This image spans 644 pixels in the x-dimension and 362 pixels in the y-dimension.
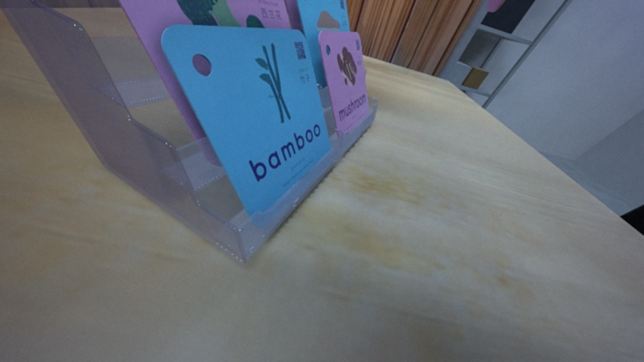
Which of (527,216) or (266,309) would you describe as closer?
(266,309)

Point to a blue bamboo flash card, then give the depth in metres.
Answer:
[258,108], 0.087 metres

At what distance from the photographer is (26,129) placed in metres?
0.11

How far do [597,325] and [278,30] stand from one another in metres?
0.22

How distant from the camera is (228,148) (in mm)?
76

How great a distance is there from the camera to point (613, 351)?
9.8 centimetres

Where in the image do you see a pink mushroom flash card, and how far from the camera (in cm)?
[343,93], 15.8 cm

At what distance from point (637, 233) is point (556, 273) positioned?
15.7cm

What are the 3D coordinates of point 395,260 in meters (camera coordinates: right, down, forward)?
(0.039, 0.042, 0.107)

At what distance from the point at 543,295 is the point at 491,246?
32mm

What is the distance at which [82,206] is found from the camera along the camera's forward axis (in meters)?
0.09

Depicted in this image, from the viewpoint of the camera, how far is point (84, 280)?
0.235ft

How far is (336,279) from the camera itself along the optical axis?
9.2 centimetres

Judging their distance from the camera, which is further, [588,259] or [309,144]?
[588,259]

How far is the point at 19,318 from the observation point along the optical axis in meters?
0.06

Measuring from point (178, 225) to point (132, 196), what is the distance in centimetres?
3.0

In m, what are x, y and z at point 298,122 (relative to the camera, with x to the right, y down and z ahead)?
(-0.013, -0.033, 0.111)

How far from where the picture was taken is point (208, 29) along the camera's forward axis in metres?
0.07

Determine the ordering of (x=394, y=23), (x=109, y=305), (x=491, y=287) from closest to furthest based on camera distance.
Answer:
(x=109, y=305) < (x=491, y=287) < (x=394, y=23)
